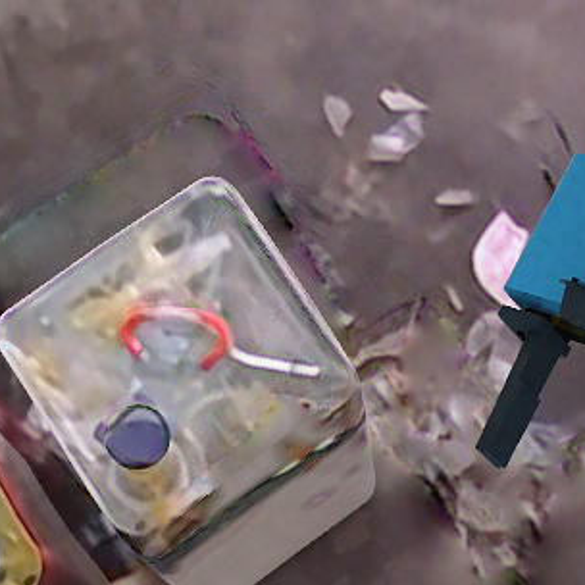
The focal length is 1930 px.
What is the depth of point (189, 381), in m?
1.619
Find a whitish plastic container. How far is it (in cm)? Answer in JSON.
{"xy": [245, 449], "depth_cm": 159.6}
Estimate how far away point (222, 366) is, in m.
1.617
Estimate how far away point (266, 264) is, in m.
1.637
